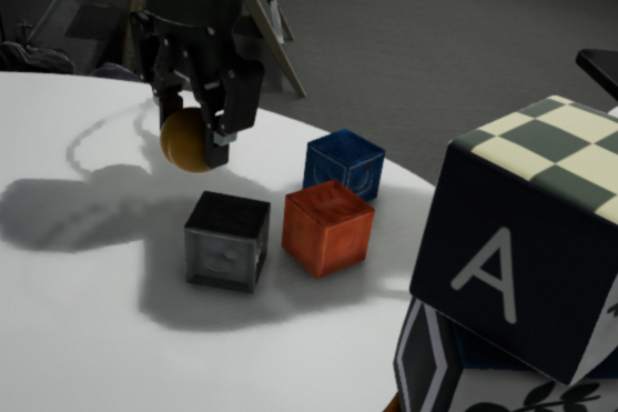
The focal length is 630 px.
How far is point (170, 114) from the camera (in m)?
0.566
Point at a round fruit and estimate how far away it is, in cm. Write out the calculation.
Location: (180, 149)
Edge pixels: (176, 111), (193, 174)
Apparent span = √((193 - 176)² + (174 - 111)²) = 65 px
Physical span ≈ 5.5 cm
Depth = focal length × physical span / apparent span = 630 × 5.5 / 65 = 53.3 cm
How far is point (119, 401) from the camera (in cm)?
40.4
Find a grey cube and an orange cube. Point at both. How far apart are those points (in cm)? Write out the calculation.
Grey cube: pixel (219, 253), depth ≈ 48.3 cm
Orange cube: pixel (335, 221), depth ≈ 50.0 cm
Gap in the image plane ≈ 9.2 cm
Depth gap = 50.0 - 48.3 = 1.7 cm
Distance = √(gap in the image plane² + depth gap²) = √(9.2² + 1.7²) = 9.4 cm
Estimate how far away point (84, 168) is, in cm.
61.0
